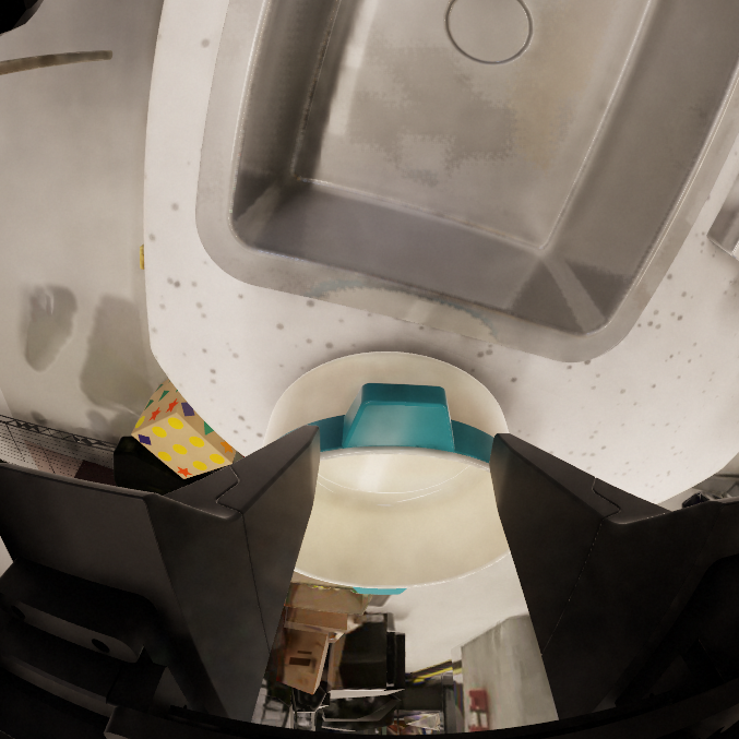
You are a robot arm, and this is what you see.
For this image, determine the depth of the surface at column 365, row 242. Approximately 17 cm.
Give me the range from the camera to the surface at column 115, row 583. Its depth is about 4 cm.
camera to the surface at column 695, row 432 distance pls Estimated at 21 cm.
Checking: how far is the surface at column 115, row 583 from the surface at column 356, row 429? Best guess: 9 cm.
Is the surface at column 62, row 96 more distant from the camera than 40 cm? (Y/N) Y.
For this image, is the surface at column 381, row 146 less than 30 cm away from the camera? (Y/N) Y.
